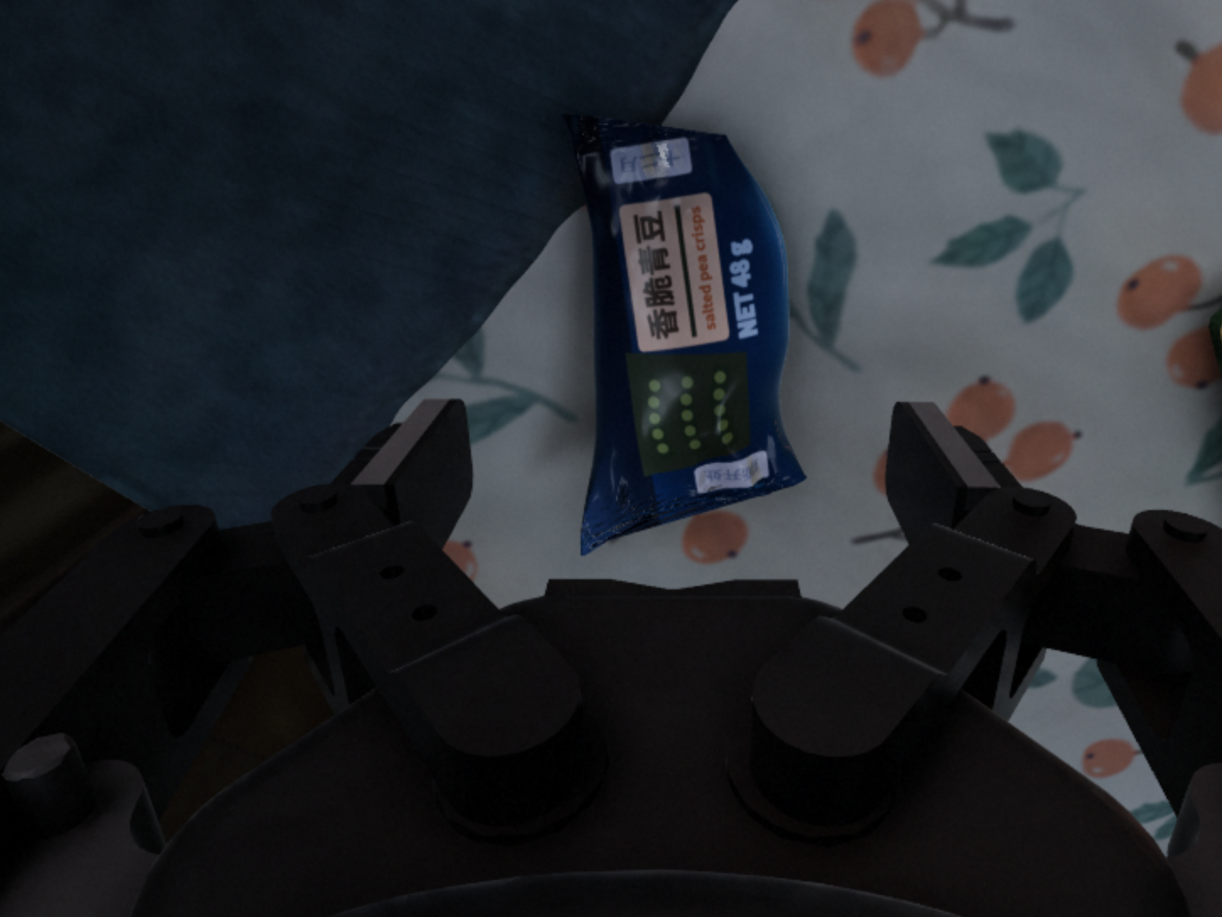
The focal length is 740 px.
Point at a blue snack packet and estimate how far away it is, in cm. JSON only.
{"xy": [702, 267], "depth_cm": 20.2}
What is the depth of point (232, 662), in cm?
10.4
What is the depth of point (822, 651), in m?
0.067
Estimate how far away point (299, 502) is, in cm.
10.3
